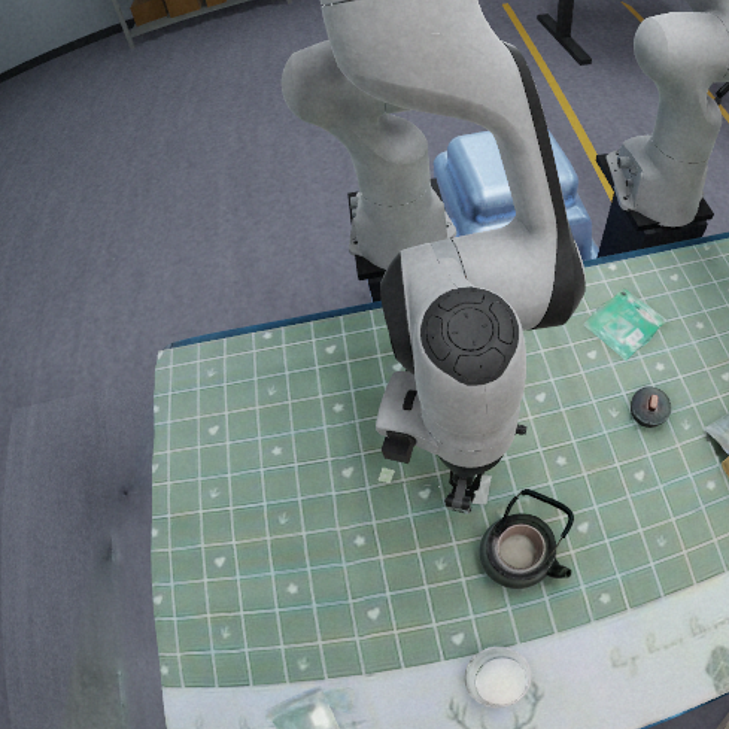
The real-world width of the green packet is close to 95 mm.
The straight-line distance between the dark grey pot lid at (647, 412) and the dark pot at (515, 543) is 260 mm.
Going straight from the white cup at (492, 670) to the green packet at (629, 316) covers 554 mm.
